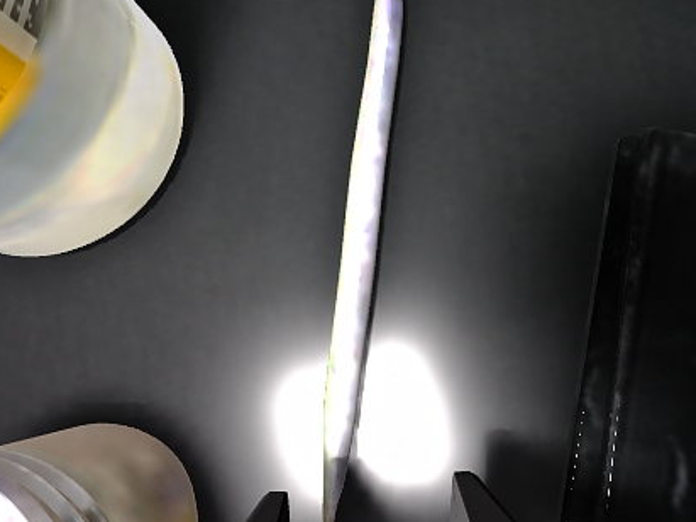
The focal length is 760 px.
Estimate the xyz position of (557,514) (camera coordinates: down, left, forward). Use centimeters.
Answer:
(4.6, -3.8, 13.8)

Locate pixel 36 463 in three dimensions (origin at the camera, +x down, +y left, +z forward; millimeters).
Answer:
(30, 46, 115)

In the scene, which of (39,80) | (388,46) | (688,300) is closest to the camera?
(39,80)

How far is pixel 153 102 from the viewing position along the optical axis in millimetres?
142

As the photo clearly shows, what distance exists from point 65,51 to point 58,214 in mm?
35

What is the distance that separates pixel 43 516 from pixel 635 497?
0.301 feet

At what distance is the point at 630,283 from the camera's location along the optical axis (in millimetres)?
132

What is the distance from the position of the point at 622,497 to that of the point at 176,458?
8.2cm

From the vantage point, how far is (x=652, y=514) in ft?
0.41

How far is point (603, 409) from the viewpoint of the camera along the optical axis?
13.6 cm

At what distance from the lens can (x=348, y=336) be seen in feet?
0.47

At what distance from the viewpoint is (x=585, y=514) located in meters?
0.13

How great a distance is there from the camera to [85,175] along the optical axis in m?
0.13

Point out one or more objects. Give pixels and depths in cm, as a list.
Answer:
- white tapered rod (353, 251): 14.6 cm

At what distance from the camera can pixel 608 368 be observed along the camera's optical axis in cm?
13.7

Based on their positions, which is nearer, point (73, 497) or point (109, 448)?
point (73, 497)

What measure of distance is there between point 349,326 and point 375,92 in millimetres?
46

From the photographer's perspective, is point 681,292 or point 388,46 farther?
point 388,46
